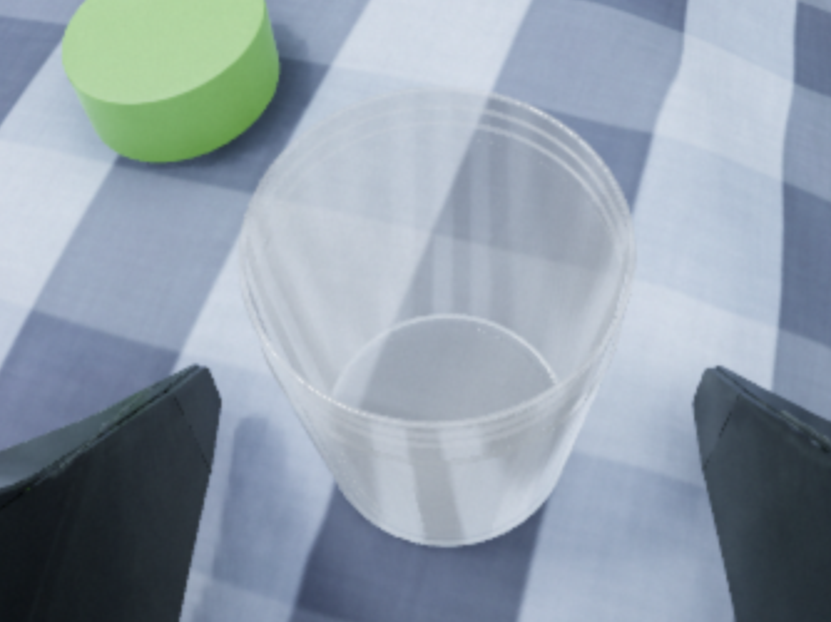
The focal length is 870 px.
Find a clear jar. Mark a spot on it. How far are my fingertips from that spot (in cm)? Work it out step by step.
Where the fingertips would meet: pixel (454, 360), depth ≈ 14.7 cm
Clear jar: pixel (439, 242), depth ≈ 14.9 cm
Ahead = object depth - fingertip depth = 14.9 - 14.7 = 0.2 cm
Right of the fingertips ≈ -0.3 cm
Down from the fingertips ≈ -2.0 cm
Distance = √(ahead² + right² + down²) = √(0.2² + (-0.3)² + (-2.0)²) = 2.0 cm
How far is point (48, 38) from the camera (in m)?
0.211
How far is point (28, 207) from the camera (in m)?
0.185
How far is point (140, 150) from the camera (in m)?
0.187
